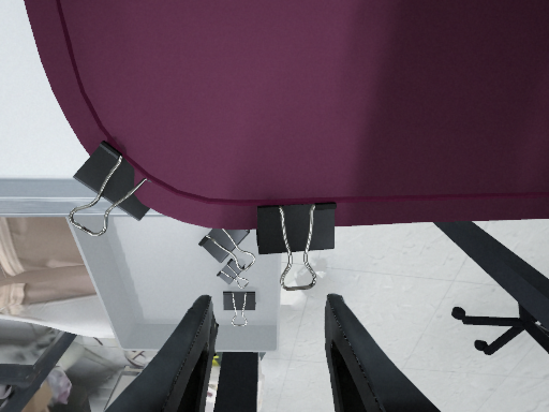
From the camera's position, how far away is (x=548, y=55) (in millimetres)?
69

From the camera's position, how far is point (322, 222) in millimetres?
74

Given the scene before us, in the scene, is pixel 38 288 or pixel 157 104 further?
pixel 38 288

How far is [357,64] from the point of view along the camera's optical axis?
69mm

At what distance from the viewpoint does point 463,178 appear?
7.4 centimetres

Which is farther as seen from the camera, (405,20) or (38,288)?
(38,288)

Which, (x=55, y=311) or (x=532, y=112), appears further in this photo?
(x=55, y=311)

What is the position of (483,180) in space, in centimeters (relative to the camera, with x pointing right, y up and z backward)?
(5.7, 0.7, -7.4)

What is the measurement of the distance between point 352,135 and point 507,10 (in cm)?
4.8

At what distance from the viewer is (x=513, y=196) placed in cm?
7.4

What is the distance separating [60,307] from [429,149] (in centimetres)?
42.9

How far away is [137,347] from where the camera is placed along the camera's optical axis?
214 millimetres

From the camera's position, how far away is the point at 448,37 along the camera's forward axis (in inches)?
2.67

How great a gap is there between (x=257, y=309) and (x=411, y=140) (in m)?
0.193

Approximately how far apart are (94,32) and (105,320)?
0.377 m

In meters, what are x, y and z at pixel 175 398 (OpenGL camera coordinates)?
(-0.022, -0.042, -0.060)

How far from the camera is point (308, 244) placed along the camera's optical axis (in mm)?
73
